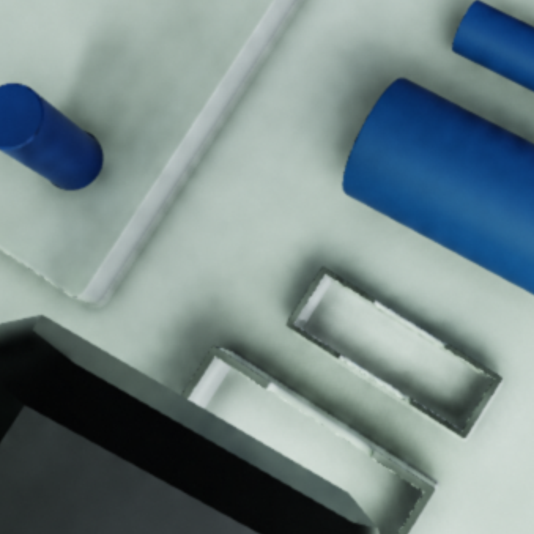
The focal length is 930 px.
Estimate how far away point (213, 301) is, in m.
0.256
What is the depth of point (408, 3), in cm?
26.1
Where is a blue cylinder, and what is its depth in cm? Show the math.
Location: (40, 142)
Edges: (23, 164), (57, 110)
Span in pixels = √((57 - 23)² + (164 - 110)²) = 64 px
True span ≈ 1.5 cm
Distance = focal length · true span / span in pixels = 930 · 1.5 / 64 = 21.8 cm
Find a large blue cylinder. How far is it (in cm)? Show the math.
Location: (393, 172)
Edges: (442, 246), (503, 127)
Span in pixels = √((503 - 442)² + (246 - 127)²) = 134 px
True span ≈ 3.2 cm
Distance = focal length · true span / span in pixels = 930 · 3.2 / 134 = 22.2 cm
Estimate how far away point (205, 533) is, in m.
0.105
